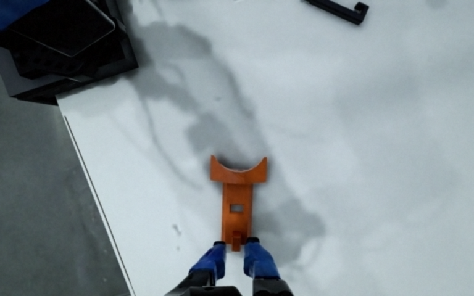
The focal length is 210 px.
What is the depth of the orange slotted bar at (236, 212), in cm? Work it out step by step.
True size ≈ 7.3 cm
Opposite edges: (235, 251), (238, 169)
Apparent size = √((238 - 235)² + (251 - 169)²) = 82 px
Distance from the camera = focal length × true size / apparent size = 210 × 7.3 / 82 = 18.7 cm
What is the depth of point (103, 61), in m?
0.174
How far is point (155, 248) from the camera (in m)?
0.208
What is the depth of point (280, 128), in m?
0.201
